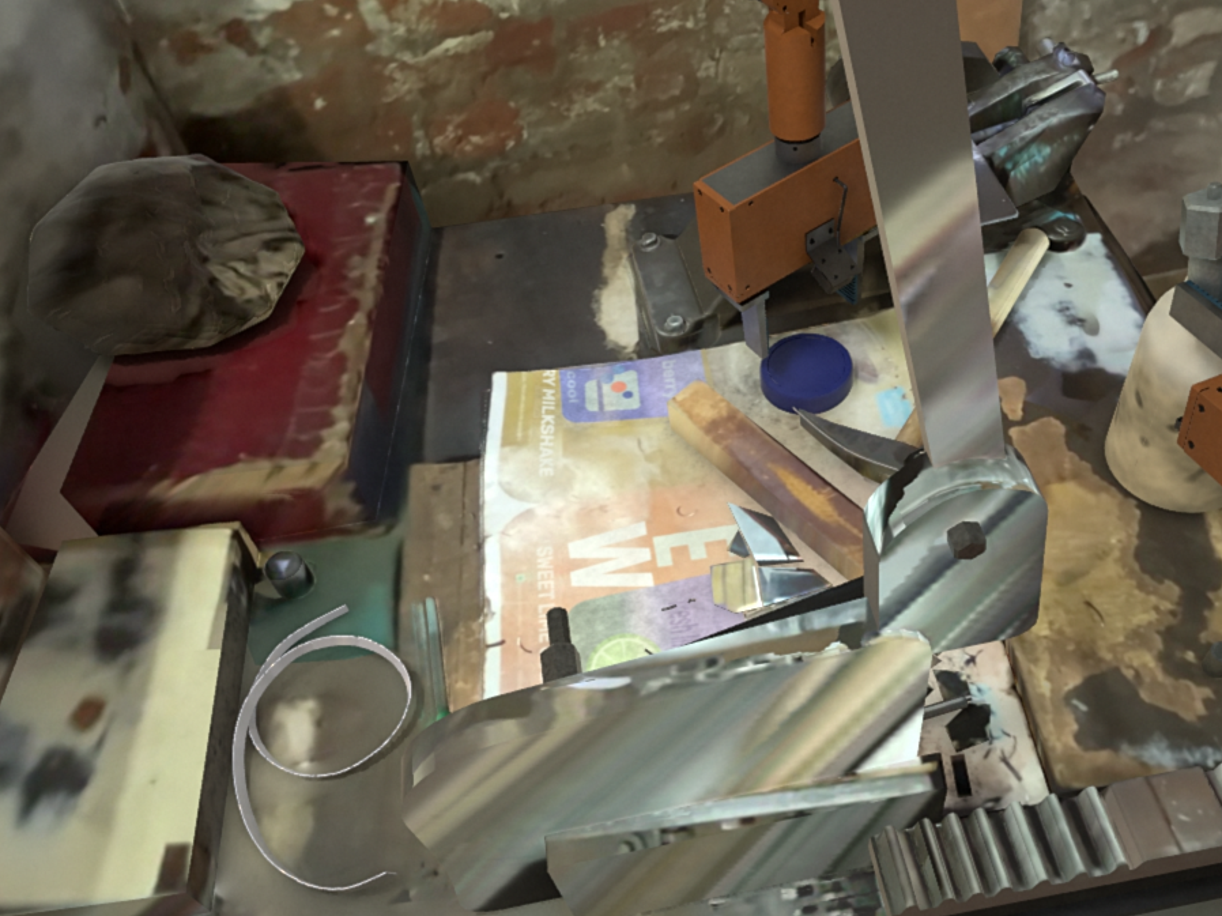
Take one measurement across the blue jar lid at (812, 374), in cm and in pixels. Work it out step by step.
Real size ≈ 8.1 cm
Edges: (759, 374), (853, 374)
Apparent size = 853 - 759 = 94 px
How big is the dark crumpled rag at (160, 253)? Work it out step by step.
Real size ≈ 24.8 cm
Edges: (28, 265), (303, 242)
Apparent size = sqrt((303 - 28)^2 + (265 - 242)^2) = 276 px
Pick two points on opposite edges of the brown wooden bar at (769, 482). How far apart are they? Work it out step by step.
Real size ≈ 4.9 cm
Edges: (755, 500), (794, 454)
Apparent size = sqrt((794 - 755)^2 + (500 - 454)^2) = 60 px
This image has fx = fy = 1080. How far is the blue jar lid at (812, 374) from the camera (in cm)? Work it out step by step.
Depth = focal length * real size / apparent size = 1080 * 8.1 / 94 = 93.1 cm
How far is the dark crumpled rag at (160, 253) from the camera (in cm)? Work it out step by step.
Depth = focal length * real size / apparent size = 1080 * 24.8 / 276 = 97.0 cm
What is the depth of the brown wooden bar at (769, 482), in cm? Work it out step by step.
Depth = focal length * real size / apparent size = 1080 * 4.9 / 60 = 88.2 cm
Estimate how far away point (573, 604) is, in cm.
83.9
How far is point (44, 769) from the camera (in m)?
0.743
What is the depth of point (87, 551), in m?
0.863
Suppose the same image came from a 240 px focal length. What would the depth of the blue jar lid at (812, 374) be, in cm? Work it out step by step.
Depth = focal length * real size / apparent size = 240 * 8.1 / 94 = 20.7 cm
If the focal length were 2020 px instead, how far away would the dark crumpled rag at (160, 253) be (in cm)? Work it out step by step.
Depth = focal length * real size / apparent size = 2020 * 24.8 / 276 = 181.5 cm
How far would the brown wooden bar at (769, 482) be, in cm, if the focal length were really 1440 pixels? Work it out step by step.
Depth = focal length * real size / apparent size = 1440 * 4.9 / 60 = 117.6 cm
